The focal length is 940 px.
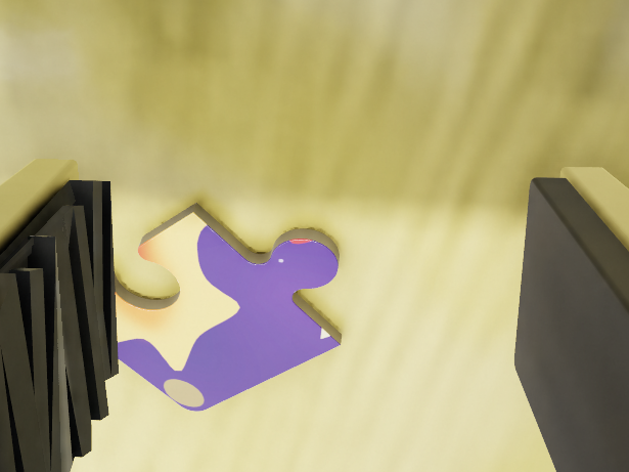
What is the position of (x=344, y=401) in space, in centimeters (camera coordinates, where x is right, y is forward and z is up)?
(0.5, 14.8, -2.6)

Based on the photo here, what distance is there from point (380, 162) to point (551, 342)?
46 mm

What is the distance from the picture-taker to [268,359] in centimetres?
13.8

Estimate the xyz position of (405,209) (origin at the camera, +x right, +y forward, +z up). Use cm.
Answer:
(1.2, 12.0, 0.3)

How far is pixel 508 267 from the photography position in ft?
0.410

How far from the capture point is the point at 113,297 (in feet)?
0.278

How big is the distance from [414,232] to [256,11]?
0.036 meters

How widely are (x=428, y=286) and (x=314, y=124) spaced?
30mm

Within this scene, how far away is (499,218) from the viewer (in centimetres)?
11.9

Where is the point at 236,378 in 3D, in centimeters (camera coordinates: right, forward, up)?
(-1.2, 14.2, -2.1)

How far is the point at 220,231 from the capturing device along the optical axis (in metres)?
0.124

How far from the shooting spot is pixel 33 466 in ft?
0.202

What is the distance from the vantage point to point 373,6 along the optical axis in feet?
0.334

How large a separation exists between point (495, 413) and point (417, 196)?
0.045 meters

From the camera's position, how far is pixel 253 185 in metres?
0.120

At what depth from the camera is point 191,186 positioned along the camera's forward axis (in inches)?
4.79
